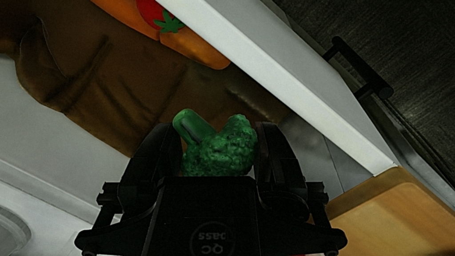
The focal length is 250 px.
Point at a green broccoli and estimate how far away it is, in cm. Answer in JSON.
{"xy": [229, 154], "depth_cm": 11.9}
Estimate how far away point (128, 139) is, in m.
0.22
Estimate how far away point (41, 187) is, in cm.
16.1
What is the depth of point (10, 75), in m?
0.19
